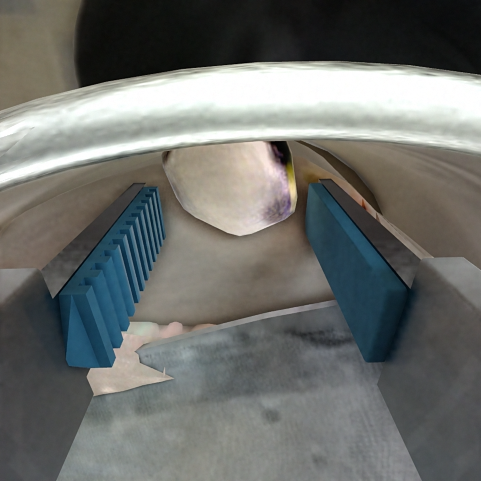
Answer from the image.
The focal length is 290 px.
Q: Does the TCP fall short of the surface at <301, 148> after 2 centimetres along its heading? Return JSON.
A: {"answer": true}
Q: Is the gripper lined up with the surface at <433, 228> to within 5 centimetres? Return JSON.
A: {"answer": false}
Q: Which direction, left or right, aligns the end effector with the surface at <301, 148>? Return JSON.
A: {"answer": "right"}
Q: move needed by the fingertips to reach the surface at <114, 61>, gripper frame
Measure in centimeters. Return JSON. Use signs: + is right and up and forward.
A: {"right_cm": -9.3, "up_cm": 4.4, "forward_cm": 19.1}
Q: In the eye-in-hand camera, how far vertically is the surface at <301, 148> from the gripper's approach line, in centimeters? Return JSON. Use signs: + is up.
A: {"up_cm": 0.9}
